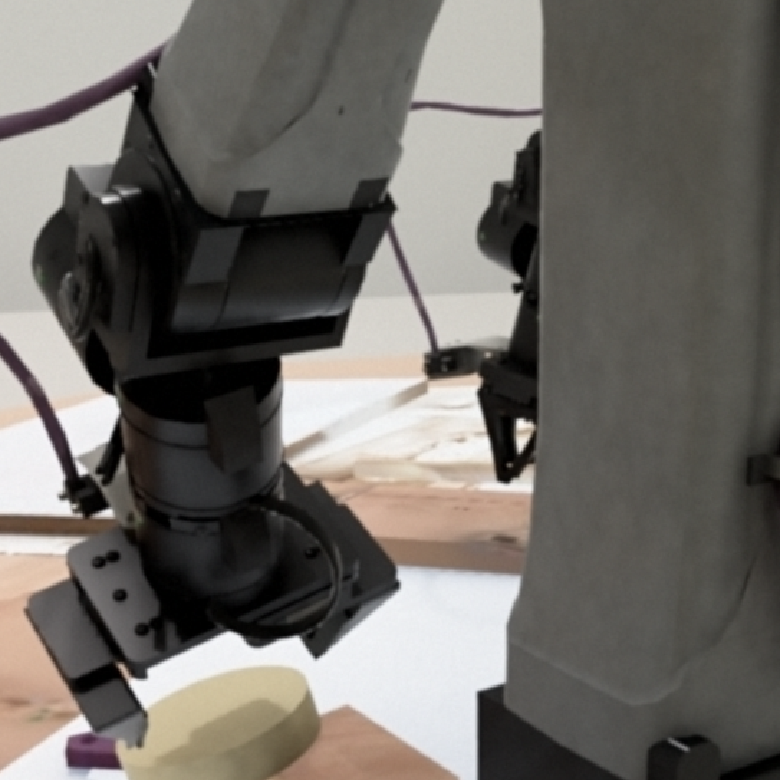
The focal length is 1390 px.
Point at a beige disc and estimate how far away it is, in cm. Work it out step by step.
Location: (223, 718)
Edges: (125, 773), (314, 698)
Apparent size = √((314 - 125)² + (773 - 698)²) = 203 px
True size ≈ 9.7 cm
Distance from the camera = focal length · true size / apparent size = 1390 · 9.7 / 203 = 66.4 cm
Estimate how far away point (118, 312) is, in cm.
42.0
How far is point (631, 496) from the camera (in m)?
0.262
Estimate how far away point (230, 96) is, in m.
0.371
